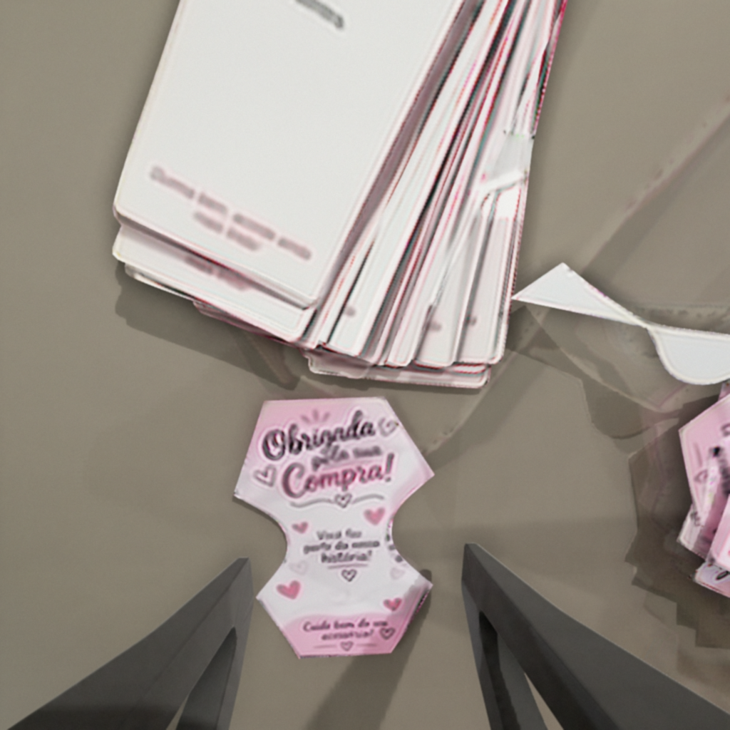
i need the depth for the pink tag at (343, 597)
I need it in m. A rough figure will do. Roughly 0.12 m.
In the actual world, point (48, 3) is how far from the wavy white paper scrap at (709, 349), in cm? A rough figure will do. Roughly 15 cm.
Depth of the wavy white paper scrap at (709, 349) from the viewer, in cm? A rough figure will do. Roughly 9 cm.
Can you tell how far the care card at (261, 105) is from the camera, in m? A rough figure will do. Roughly 0.08 m.
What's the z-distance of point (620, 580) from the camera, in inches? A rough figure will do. Roughly 5 in.
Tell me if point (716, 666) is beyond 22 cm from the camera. No.
